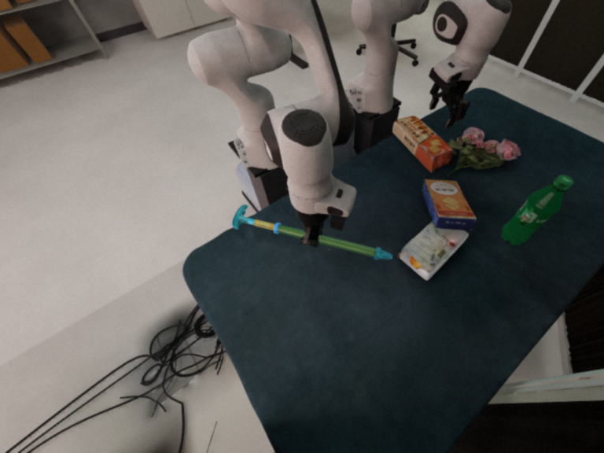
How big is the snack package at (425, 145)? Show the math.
Physical size ≈ 23.4 cm
Endpoints: (399, 118), (444, 164)
Size in the image = √((444 − 399)² + (164 − 118)²) = 64 px
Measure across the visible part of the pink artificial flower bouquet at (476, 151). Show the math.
Physical size ≈ 14.5 cm
Endpoints: (471, 127), (481, 169)
Size in the image = √((481 − 471)² + (169 − 127)²) = 43 px
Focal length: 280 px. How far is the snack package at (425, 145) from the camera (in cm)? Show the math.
Distance from the camera = focal length × physical size / size in the image = 280 × 23.4 / 64 = 102.4 cm
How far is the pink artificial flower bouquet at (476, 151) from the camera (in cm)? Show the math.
Distance from the camera = focal length × physical size / size in the image = 280 × 14.5 / 43 = 94.4 cm
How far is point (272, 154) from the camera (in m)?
0.49
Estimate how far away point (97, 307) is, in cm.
144.6
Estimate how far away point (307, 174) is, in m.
0.46
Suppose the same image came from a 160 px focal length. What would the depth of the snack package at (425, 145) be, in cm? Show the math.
Distance from the camera = focal length × physical size / size in the image = 160 × 23.4 / 64 = 58.5 cm
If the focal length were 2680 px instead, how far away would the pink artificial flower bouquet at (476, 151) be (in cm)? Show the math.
Distance from the camera = focal length × physical size / size in the image = 2680 × 14.5 / 43 = 903.7 cm
